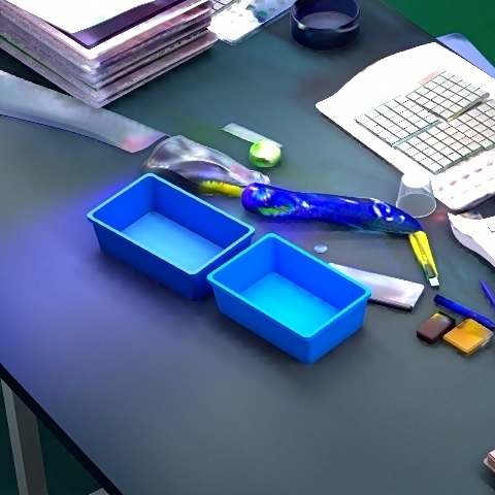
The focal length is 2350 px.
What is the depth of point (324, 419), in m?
3.869
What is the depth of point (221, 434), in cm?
384.8
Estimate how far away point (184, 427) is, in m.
3.864
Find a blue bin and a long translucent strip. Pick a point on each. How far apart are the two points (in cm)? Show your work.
Blue bin: at (161, 217), depth ≈ 429.1 cm
Long translucent strip: at (129, 139), depth ≈ 447.5 cm
Offset across the image ≈ 16.7 cm
Depth offset = 447.5 − 429.1 = 18.4 cm
Distance = √(offset across the image² + depth offset²) = √(16.7² + 18.4²) = 24.8 cm
